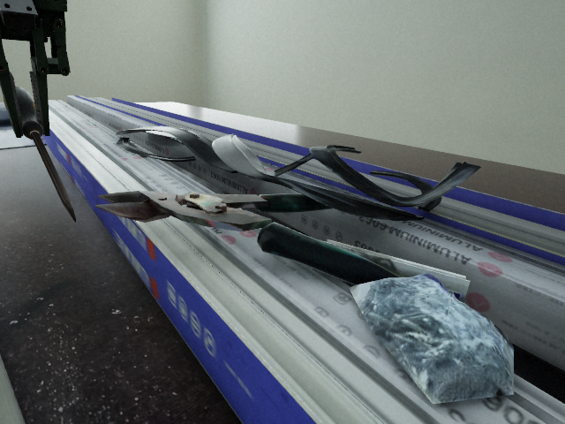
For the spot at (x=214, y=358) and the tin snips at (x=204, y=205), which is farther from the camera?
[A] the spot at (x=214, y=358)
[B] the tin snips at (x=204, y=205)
B
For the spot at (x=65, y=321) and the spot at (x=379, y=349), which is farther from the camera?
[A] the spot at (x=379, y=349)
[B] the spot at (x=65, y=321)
B
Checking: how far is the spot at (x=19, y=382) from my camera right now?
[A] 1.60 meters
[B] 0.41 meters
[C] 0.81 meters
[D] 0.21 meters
D
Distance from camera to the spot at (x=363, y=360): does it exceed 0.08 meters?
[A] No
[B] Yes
B
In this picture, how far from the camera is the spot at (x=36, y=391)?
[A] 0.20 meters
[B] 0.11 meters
A
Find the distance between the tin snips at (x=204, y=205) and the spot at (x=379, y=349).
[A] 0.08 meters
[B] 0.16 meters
B
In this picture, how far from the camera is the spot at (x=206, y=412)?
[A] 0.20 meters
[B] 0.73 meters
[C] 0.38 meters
A
